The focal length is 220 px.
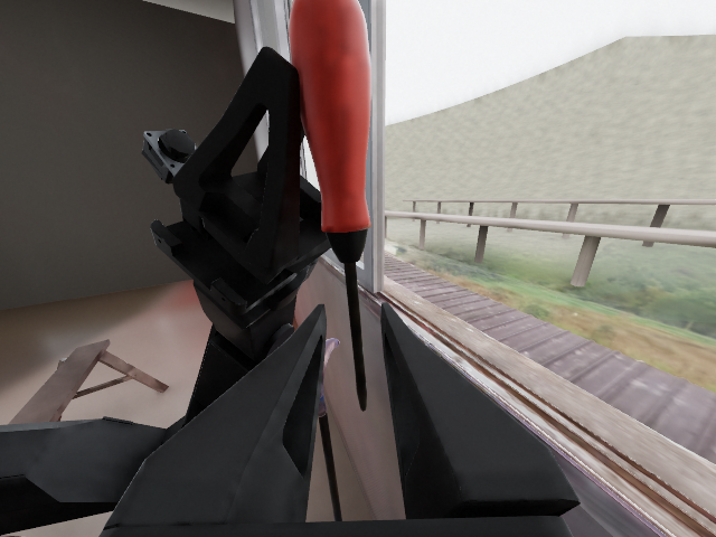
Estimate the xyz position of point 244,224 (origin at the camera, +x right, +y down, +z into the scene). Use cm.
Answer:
(-5.6, -2.2, 10.6)

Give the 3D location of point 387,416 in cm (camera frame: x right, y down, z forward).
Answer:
(6.4, 32.1, 46.6)

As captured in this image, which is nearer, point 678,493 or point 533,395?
point 678,493

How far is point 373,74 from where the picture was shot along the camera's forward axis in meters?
0.377

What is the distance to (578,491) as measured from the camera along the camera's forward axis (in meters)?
0.167

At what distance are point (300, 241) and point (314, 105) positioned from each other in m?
0.071

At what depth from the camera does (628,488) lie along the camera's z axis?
0.174 metres

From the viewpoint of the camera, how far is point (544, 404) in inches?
9.67

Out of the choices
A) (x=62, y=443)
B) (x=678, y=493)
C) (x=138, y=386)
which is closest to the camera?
(x=678, y=493)

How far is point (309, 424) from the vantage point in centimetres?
8.2

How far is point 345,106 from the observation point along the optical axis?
0.072 m

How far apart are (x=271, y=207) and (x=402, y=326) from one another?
0.073m

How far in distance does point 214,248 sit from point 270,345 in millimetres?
130

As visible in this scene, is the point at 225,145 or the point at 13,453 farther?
the point at 13,453

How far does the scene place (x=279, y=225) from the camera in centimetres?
9.4

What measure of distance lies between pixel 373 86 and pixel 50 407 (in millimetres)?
1420

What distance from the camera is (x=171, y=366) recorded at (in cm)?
141.9
